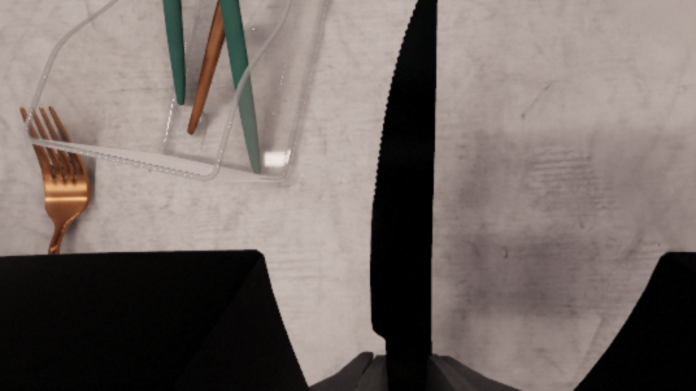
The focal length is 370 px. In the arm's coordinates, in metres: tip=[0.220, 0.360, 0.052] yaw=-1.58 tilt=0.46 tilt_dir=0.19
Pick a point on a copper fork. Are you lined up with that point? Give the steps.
Copper fork: at (73, 194)
Spot straight below the gripper: (416, 290)
Gap right in the image ≈ -0.188 m
Gap up in the image ≈ 0.047 m
Image right, in the arm's axes = (cos(yaw), sin(yaw)) = (cos(-1.58), sin(-1.58)) = (-0.009, -1.000)
Image up, in the arm's axes = (-sin(yaw), cos(yaw)) = (1.000, -0.009)
Move = gap right × image right + gap up × image up = -0.188 × (-0.009, -1.000) + 0.047 × (1.000, -0.009) = (0.049, 0.188) m
Goal = tip + move = (0.220, 0.360) + (0.049, 0.188) = (0.269, 0.548) m
Distance to move = √(0.049² + 0.188²) = 0.194 m
Lined up (within 0.02 m)? 0.194 ≥ 0.02, so no
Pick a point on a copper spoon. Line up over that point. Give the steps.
Copper spoon: at (213, 46)
Spot straight below the gripper: (416, 290)
Gap right in the image ≈ -0.095 m
Gap up in the image ≈ 0.118 m
Image right, in the arm's axes = (cos(yaw), sin(yaw)) = (cos(-1.58), sin(-1.58)) = (-0.009, -1.000)
Image up, in the arm's axes = (-sin(yaw), cos(yaw)) = (1.000, -0.009)
Move = gap right × image right + gap up × image up = -0.095 × (-0.009, -1.000) + 0.118 × (1.000, -0.009) = (0.119, 0.094) m
Goal = tip + move = (0.220, 0.360) + (0.119, 0.094) = (0.339, 0.454) m
Distance to move = √(0.119² + 0.094²) = 0.152 m
Lined up already (within 0.02 m)? 0.152 ≥ 0.02, so no
